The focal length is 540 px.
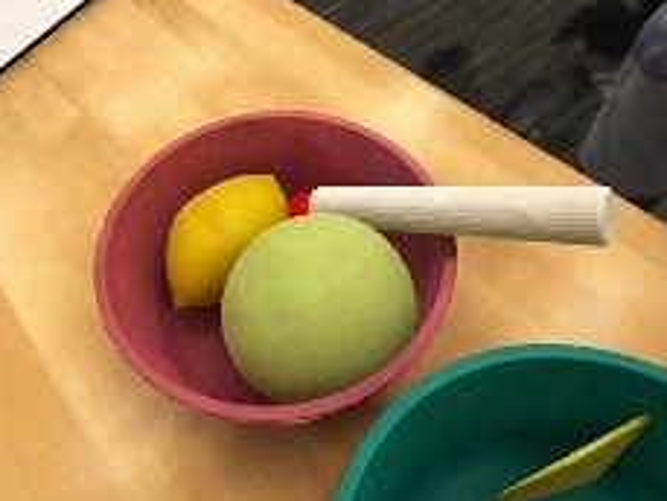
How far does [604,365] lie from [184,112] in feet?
0.747

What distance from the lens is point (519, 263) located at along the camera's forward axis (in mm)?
238

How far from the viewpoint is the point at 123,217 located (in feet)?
0.619

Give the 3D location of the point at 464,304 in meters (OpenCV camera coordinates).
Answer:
(0.049, 0.019, 0.227)

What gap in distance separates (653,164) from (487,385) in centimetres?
38.6

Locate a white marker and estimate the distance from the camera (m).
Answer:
(388,214), 0.182 m

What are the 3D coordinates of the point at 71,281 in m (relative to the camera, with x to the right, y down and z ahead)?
(-0.118, 0.012, 0.228)

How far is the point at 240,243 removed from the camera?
7.45 inches

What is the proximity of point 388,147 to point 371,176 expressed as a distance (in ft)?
0.058

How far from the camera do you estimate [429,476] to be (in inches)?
7.00

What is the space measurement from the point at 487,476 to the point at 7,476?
16.2 cm

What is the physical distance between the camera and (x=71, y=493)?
0.609 feet

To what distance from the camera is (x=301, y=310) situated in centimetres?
15.2

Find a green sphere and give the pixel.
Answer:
[295,301]

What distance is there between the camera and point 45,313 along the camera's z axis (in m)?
0.220

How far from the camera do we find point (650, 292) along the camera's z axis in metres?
0.232
